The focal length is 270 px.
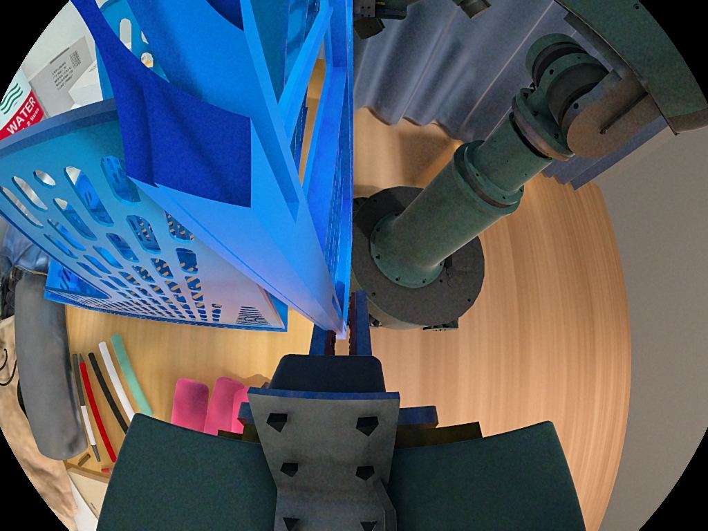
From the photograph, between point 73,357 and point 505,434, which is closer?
point 505,434

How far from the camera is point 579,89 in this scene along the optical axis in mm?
178

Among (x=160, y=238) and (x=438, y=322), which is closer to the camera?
(x=160, y=238)

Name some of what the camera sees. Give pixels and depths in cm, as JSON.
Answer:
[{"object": "blue plastic organizer", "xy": [249, 175], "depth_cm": 2.0}, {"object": "green highlighter", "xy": [132, 386], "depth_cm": 20.1}, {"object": "white marker", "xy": [105, 352], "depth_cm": 20.3}, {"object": "black pen", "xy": [121, 422], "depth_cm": 18.4}, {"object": "grey pen", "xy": [75, 366], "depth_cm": 18.4}, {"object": "dark grey rounded case", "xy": [59, 331], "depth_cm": 17.2}]

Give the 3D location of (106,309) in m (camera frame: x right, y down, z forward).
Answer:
(-0.294, 0.052, 0.219)

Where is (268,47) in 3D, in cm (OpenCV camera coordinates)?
(-3.2, -8.2, 7.4)

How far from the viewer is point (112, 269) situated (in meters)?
0.080

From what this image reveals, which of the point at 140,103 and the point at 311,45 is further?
the point at 311,45

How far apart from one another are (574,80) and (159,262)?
52.7 centimetres

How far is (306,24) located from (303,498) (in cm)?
30.1

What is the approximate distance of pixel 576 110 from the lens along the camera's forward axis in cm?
18.6

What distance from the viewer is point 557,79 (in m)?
0.202

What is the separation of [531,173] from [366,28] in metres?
0.411

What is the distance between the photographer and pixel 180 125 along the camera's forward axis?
0.013 metres

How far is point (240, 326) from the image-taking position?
0.844ft

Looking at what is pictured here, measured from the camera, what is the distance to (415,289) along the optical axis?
78.5 cm

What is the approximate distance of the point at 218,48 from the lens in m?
0.011

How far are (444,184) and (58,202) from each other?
624 mm
